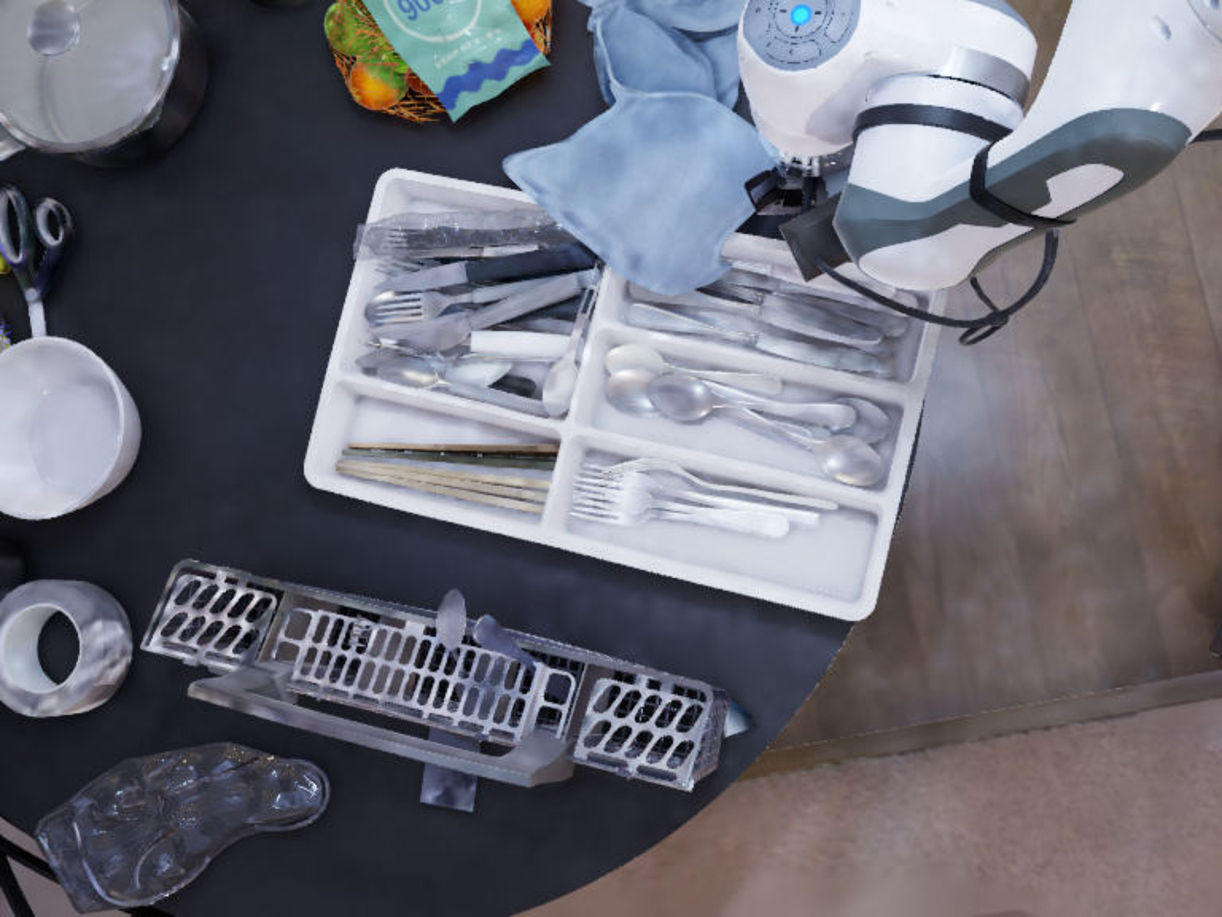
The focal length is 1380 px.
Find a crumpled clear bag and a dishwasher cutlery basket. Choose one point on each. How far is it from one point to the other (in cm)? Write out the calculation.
Crumpled clear bag: at (134, 846), depth ≈ 120.9 cm
Dishwasher cutlery basket: at (299, 628), depth ≈ 114.3 cm
Gap across the image ≈ 25.5 cm
Depth gap = 120.9 - 114.3 = 6.6 cm
Distance = sqrt(gap across the image^2 + depth gap^2) = sqrt(25.5^2 + 6.6^2) = 26.3 cm
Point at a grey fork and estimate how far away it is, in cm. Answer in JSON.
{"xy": [439, 301], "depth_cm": 121.0}
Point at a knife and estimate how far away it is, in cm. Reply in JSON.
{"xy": [828, 322], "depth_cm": 115.2}
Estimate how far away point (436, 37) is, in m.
1.197
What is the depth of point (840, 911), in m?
1.809
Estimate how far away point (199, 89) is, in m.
1.294
